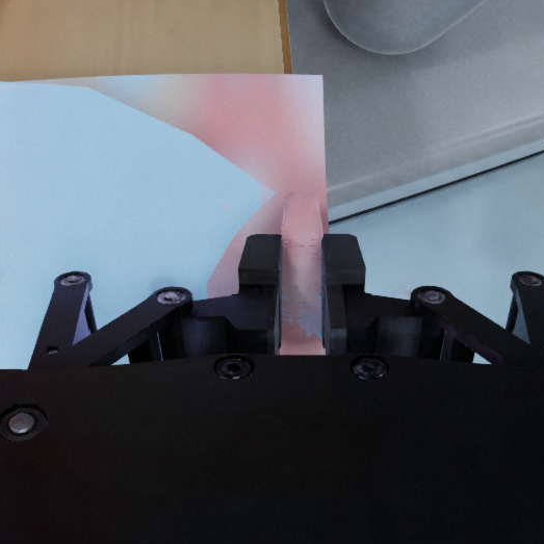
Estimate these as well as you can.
the point at [390, 27] z-depth - 46 cm.
depth to the point at [32, 167] - 11 cm.
Euclidean distance the point at [67, 250] to the point at [260, 101] - 6 cm.
camera depth of the point at [48, 222] - 11 cm.
camera depth of the point at [276, 243] - 10 cm.
